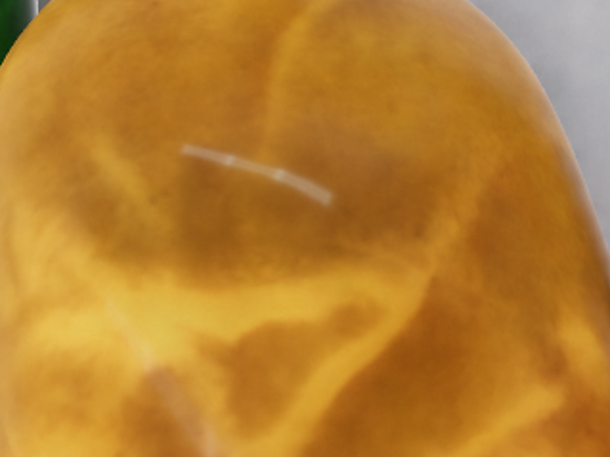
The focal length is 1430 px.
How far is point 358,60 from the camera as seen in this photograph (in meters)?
0.12

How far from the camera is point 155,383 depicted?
0.397 feet

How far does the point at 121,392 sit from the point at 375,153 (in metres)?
0.03

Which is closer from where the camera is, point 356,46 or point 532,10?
point 356,46

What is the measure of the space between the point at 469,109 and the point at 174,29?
0.03 meters

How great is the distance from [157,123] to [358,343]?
0.99 inches

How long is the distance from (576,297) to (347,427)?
26mm

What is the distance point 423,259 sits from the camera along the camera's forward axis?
12.2cm

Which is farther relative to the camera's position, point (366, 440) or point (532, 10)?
point (532, 10)

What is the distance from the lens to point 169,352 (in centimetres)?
12.0

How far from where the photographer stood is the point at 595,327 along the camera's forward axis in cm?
13.3

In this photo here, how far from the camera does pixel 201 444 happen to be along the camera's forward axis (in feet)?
0.40

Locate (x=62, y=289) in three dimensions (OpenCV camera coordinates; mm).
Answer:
(-21, 5, 123)

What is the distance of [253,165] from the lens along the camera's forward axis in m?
0.12

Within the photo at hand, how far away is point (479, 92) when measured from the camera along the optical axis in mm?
129

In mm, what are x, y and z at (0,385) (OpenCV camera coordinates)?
(-28, 14, 131)
